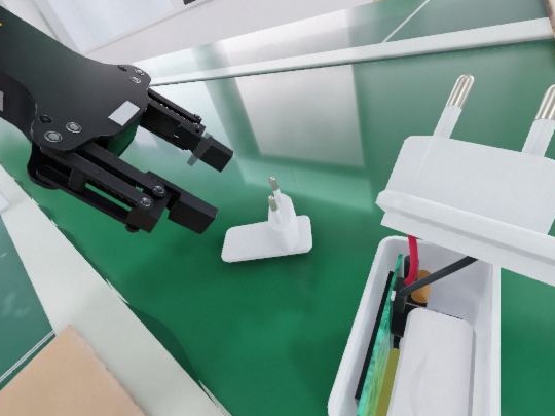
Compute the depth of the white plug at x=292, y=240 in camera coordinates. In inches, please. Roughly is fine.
7

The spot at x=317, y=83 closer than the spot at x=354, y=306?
no

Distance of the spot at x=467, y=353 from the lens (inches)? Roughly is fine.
3

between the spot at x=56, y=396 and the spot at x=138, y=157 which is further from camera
spot at x=138, y=157

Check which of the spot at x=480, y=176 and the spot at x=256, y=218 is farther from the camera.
spot at x=256, y=218

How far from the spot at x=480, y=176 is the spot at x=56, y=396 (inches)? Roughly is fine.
8

